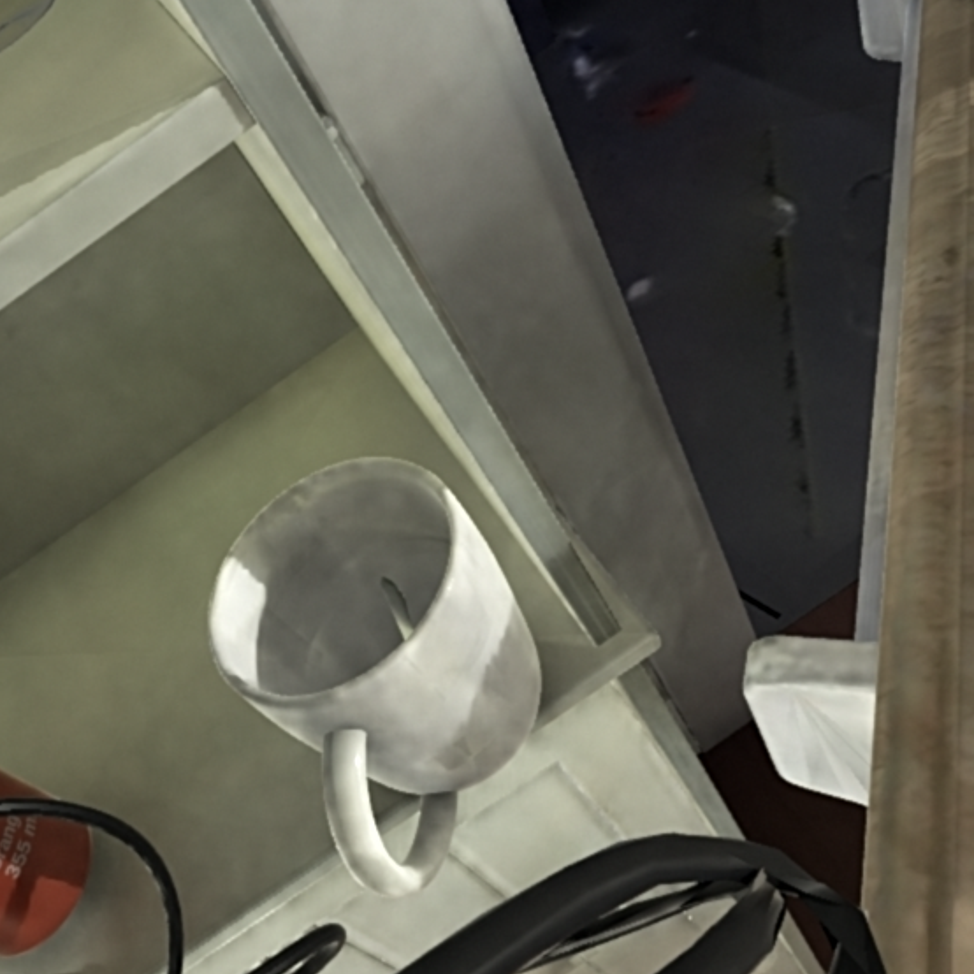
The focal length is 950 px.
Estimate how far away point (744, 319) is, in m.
1.59
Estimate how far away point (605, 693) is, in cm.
39.2
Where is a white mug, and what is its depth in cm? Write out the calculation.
Pixel: (322, 677)
Opposite edges: (279, 495), (470, 787)
Size in pixels = sqrt((470 - 279)**2 + (787 - 495)**2) = 349 px
Real size ~ 12.1 cm
Distance = focal length * real size / size in pixels = 950 * 12.1 / 349 = 32.9 cm
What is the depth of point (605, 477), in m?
0.81
